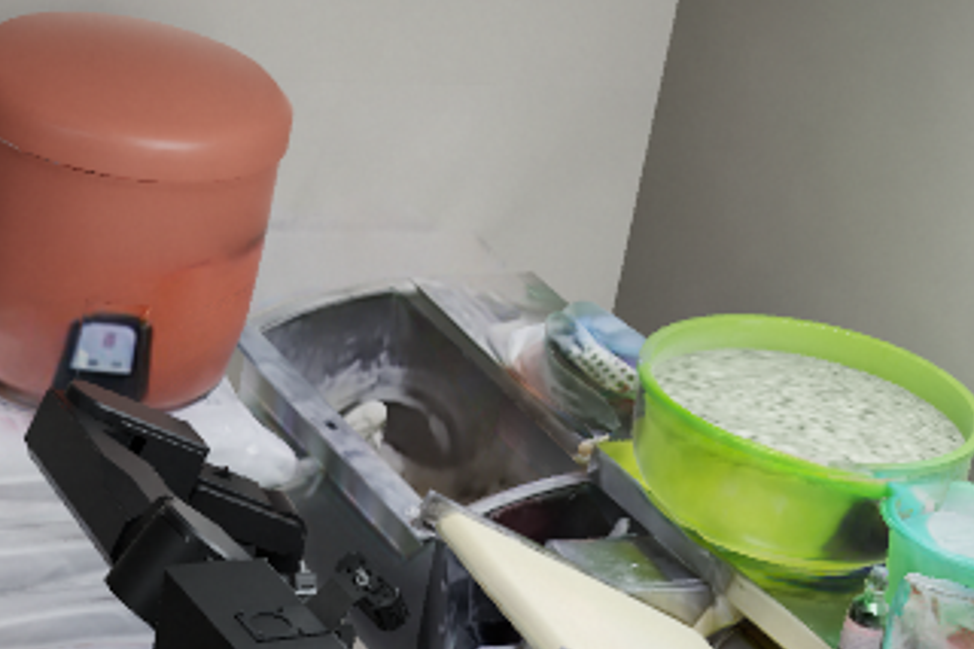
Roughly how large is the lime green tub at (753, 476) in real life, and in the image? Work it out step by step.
Physical span ≈ 37.8 cm
Edge pixels: (636, 402), (952, 481)
Apparent span = √((952 − 636)² + (481 − 402)²) = 326 px
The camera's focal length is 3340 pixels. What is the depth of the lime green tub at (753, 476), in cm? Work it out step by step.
Distance from the camera = focal length × physical span / apparent span = 3340 × 37.8 / 326 = 387.3 cm
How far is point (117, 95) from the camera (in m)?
4.051
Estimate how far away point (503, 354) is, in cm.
444.3
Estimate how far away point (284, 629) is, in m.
3.171
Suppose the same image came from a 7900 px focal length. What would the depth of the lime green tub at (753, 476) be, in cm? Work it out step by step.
Distance from the camera = focal length × physical span / apparent span = 7900 × 37.8 / 326 = 916.0 cm
